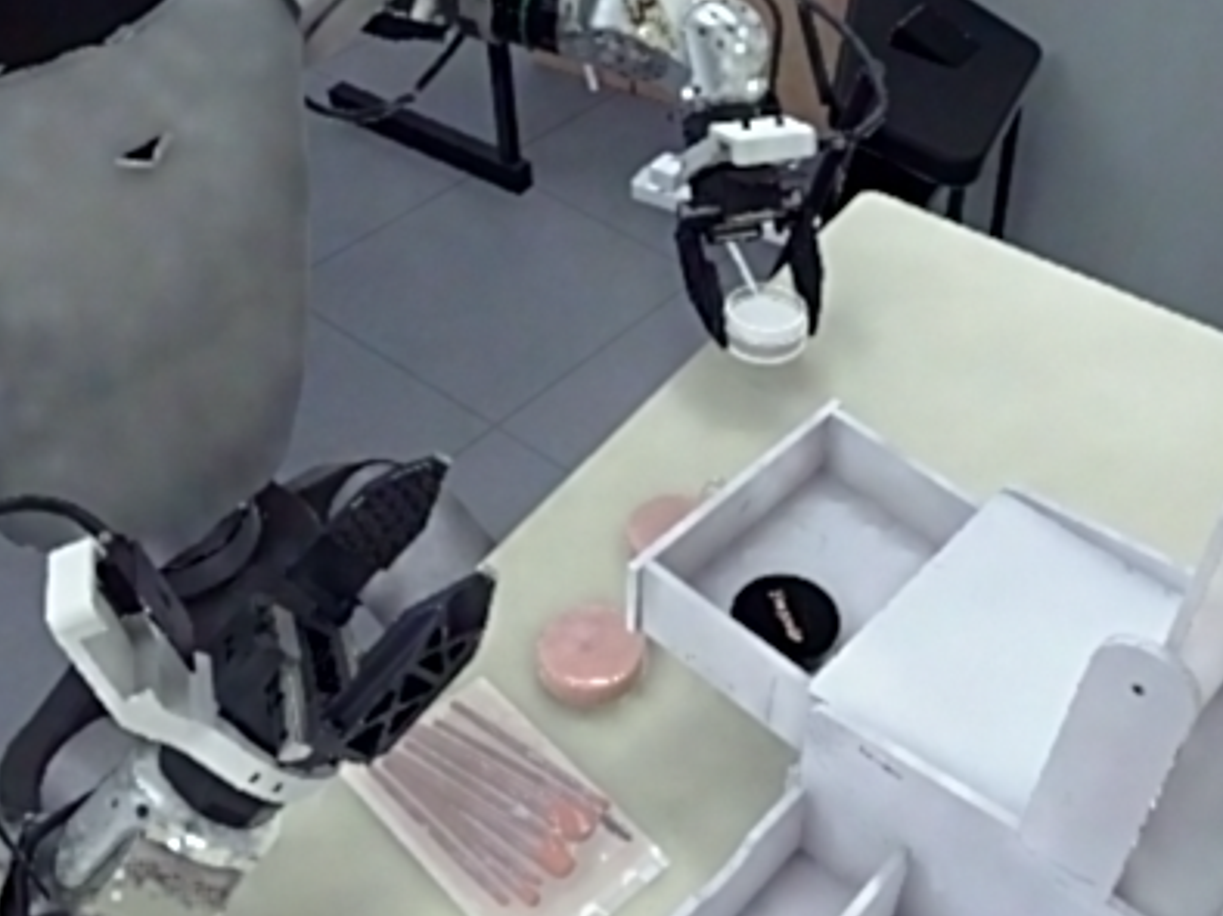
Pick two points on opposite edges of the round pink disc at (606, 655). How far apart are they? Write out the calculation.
Physical size ≈ 5.4 cm
Opposite edges: (537, 655), (644, 655)
Size in the image = 644 - 537 = 107 px
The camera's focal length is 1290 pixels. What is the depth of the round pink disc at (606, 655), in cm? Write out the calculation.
Distance from the camera = focal length × physical size / size in the image = 1290 × 5.4 / 107 = 65.1 cm
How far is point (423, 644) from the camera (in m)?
0.419
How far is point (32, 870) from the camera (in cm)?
46.5
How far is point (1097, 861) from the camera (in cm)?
46.0
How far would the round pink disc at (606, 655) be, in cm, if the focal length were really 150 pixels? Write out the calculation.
Distance from the camera = focal length × physical size / size in the image = 150 × 5.4 / 107 = 7.6 cm
